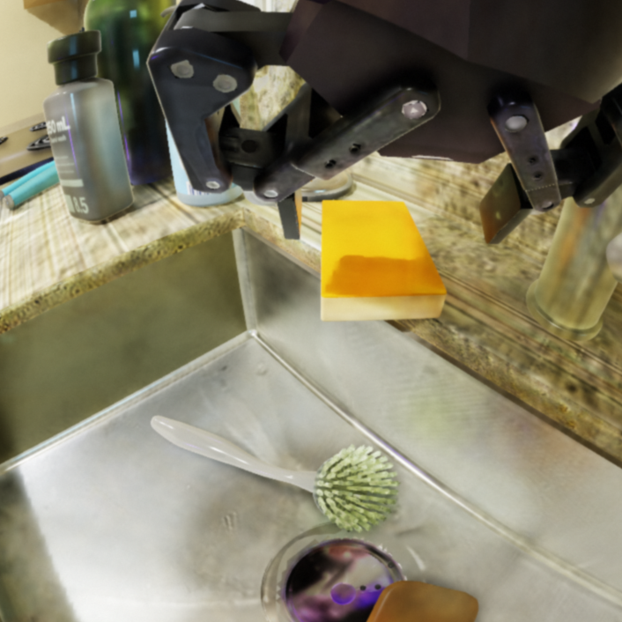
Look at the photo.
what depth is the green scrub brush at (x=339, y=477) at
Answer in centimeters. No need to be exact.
Looks like 26cm.
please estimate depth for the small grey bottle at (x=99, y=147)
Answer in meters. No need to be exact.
Estimated at 0.25m.
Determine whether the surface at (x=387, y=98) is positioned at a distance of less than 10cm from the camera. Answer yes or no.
yes
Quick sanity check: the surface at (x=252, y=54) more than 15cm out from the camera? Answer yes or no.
no
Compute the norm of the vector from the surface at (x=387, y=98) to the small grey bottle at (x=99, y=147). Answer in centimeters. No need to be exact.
28cm or so.
